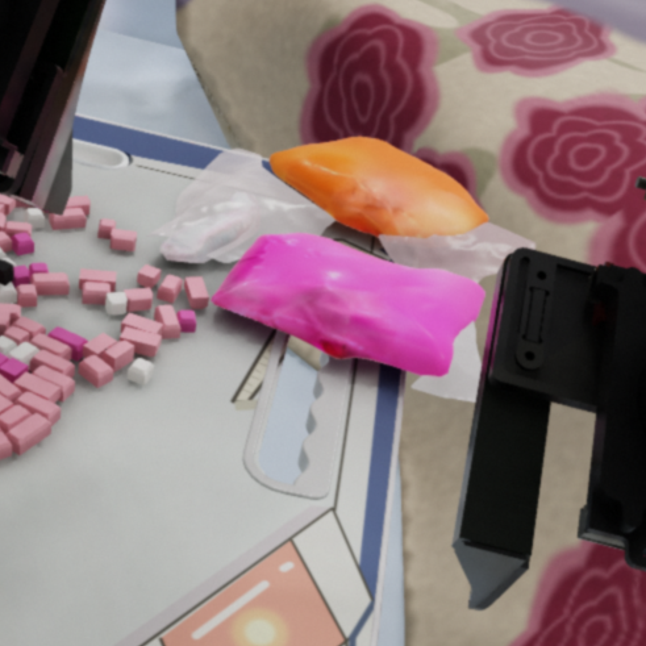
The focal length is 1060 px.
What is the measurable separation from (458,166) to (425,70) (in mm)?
123

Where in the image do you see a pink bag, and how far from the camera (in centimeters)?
[341,313], 48.3 centimeters

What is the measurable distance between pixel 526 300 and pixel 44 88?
186 millimetres

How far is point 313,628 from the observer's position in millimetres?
375

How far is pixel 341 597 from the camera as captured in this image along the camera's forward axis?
1.271 feet

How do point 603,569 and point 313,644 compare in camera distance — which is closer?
point 313,644

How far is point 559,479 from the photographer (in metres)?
0.752

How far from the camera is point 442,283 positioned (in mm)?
519

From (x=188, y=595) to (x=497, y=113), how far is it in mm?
622

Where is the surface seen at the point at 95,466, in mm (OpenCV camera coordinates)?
(-87, 55, 416)

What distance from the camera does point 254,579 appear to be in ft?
1.269

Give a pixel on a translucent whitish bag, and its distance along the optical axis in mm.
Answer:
(244,213), 550 mm

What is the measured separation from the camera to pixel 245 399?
0.462m

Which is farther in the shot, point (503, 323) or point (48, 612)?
point (48, 612)

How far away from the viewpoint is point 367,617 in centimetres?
38.2

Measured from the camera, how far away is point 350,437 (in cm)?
45.5

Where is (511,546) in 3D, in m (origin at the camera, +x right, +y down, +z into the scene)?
(0.055, 0.065, 0.309)

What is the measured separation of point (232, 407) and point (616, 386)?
0.633 ft

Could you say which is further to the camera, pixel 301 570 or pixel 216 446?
pixel 216 446
